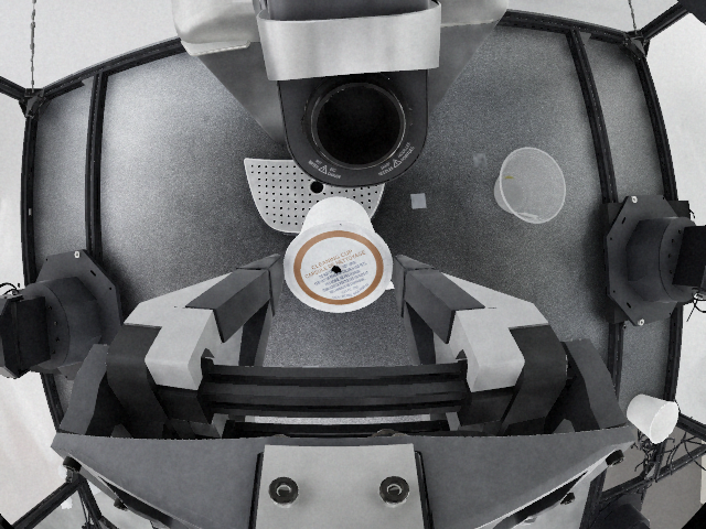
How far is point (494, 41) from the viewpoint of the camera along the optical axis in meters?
0.477

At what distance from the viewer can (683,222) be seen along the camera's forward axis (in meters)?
0.373

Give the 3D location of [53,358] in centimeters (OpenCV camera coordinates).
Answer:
(-41.2, 13.0, 37.5)

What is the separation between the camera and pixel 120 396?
8.0cm

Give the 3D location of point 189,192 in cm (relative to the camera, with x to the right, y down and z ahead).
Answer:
(-23.5, -10.3, 48.3)

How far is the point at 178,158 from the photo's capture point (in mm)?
482

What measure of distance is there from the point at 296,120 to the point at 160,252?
1.221ft

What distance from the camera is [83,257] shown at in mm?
442

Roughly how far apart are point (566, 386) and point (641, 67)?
0.725 metres

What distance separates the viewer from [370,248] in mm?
164

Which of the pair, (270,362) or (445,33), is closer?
(445,33)

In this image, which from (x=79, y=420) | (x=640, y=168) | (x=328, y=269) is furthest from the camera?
(x=640, y=168)

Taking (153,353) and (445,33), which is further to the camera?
(445,33)

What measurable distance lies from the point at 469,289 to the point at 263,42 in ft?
0.509

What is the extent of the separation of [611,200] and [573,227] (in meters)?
0.083

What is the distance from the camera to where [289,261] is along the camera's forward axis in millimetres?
165

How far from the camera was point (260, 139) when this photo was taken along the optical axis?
48.2cm
